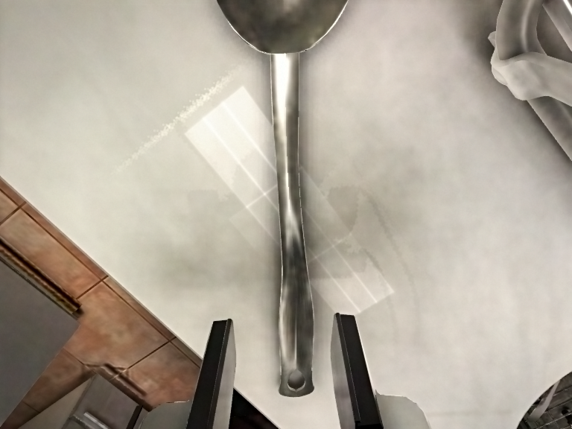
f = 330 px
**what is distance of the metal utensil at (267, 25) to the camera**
Approximately 4.2 inches.

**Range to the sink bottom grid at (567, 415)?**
Approximately 19.8 inches.

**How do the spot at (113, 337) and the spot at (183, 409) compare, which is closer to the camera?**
The spot at (183, 409).

